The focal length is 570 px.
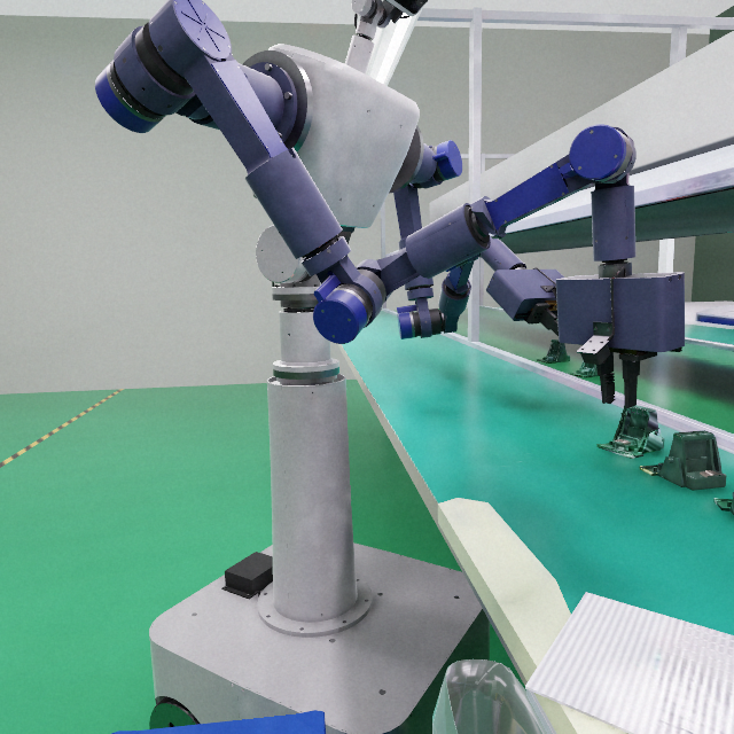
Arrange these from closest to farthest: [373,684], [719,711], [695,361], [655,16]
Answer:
[719,711]
[373,684]
[695,361]
[655,16]

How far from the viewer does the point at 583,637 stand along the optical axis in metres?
0.36

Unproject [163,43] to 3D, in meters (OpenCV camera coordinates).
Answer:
(-0.231, -0.368, 0.644)

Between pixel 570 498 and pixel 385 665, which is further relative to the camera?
pixel 385 665

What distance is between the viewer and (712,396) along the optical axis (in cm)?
104.3

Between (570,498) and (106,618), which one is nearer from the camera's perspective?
(570,498)

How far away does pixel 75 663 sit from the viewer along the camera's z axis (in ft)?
5.06

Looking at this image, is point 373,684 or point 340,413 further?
point 340,413

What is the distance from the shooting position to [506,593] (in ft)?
1.36

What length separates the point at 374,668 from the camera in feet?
3.38

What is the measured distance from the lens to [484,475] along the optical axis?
66.1cm

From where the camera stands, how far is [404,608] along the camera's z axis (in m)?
1.21

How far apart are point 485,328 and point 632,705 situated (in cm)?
216.7

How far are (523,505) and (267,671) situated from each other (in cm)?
69.8

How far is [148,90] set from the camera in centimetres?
68.1

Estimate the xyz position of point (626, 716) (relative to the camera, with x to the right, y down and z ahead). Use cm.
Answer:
(13.6, 18.2, 29.6)

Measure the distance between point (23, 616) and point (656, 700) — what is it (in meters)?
2.00

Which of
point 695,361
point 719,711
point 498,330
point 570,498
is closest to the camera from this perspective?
point 719,711

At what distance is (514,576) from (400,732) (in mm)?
625

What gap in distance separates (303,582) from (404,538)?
1148 millimetres

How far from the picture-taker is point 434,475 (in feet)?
2.18

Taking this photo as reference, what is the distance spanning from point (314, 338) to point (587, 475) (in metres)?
0.60

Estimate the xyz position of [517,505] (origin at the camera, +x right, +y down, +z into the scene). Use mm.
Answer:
(153, 140, 574)
